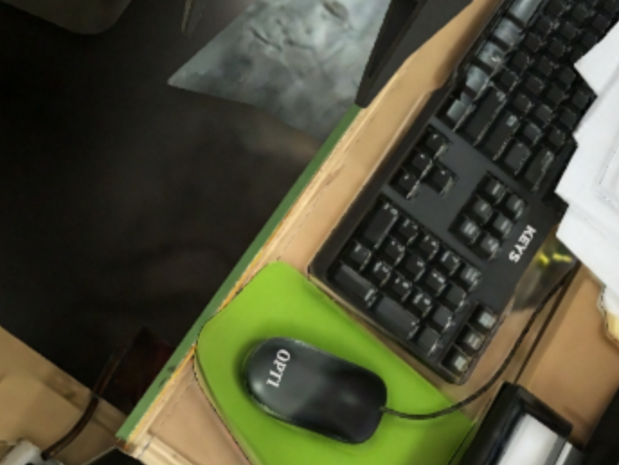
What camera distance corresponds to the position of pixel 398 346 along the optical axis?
3.051 ft

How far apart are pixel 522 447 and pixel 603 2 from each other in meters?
0.374

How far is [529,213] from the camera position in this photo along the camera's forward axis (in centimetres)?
95.1

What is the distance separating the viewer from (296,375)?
0.878 m

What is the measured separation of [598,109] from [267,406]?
33.7cm

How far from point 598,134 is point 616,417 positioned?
8.38 inches

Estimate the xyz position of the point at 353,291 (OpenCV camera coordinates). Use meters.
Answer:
(0.032, 0.043, 0.899)

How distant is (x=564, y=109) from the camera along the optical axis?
96.5cm

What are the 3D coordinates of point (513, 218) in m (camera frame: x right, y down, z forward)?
(0.159, -0.010, 0.946)

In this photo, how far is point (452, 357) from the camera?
2.993 ft

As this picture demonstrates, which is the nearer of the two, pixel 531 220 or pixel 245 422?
pixel 245 422

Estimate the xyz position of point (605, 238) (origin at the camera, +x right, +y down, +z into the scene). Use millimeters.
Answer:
(225, 5, 919)

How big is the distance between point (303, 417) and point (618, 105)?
13.33 inches

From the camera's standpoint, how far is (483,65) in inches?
37.45

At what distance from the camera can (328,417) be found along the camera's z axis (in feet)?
2.906

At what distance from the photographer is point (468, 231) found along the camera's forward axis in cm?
92.8

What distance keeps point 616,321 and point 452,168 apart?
0.556 feet

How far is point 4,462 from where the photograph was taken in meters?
1.063
